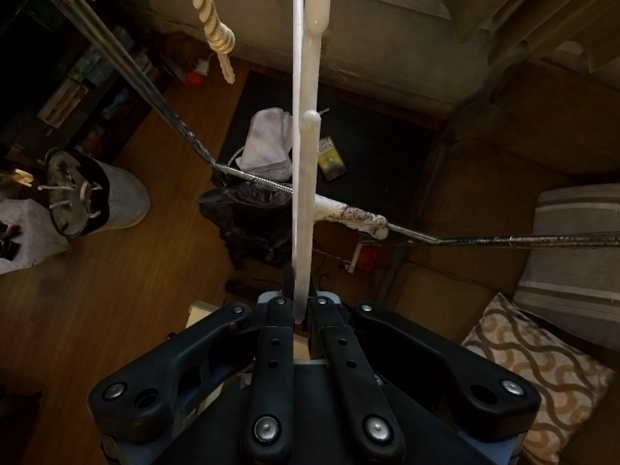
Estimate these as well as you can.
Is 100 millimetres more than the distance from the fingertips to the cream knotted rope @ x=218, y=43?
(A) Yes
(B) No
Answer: B
